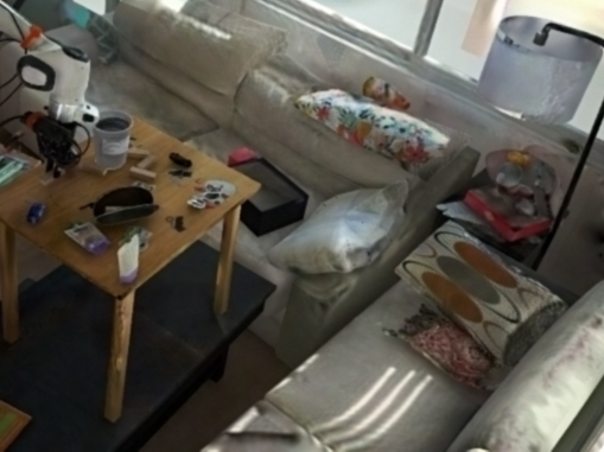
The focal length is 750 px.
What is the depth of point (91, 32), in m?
3.79
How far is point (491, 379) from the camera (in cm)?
232.1
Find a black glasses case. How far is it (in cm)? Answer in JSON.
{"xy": [138, 207], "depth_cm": 191.9}
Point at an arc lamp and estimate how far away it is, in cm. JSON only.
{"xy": [514, 81], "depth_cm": 252.4}
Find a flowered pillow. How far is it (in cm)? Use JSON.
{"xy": [396, 144], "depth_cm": 289.9}
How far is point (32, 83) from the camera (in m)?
1.88
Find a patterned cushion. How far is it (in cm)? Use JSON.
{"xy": [476, 271], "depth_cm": 249.5}
